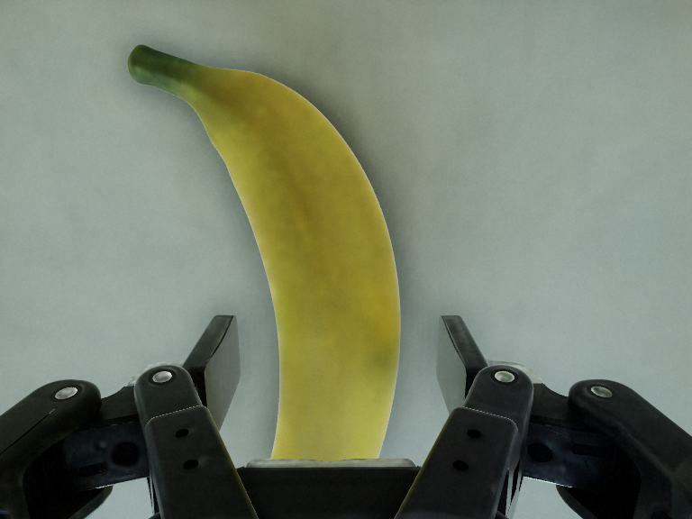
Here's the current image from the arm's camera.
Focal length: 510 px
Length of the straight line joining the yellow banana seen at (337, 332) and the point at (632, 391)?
About 69 millimetres

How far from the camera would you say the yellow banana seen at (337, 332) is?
About 135 millimetres

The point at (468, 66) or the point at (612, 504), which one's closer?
The point at (612, 504)

